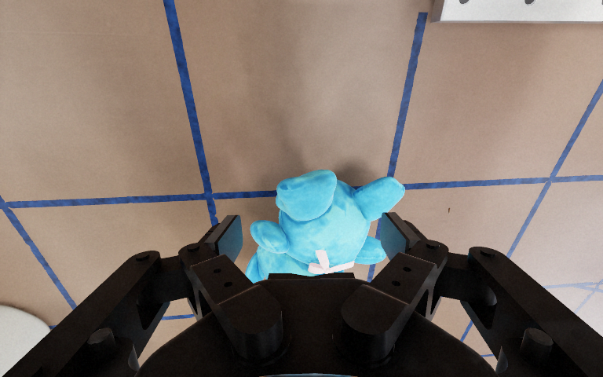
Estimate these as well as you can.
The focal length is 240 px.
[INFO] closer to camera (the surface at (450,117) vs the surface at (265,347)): The surface at (265,347)
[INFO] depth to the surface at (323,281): 8 centimetres
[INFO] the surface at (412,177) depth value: 33 centimetres
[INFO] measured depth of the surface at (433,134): 30 centimetres
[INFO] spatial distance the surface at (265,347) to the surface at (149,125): 29 centimetres
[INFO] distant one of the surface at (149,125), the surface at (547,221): The surface at (547,221)
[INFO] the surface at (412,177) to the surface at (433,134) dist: 6 centimetres
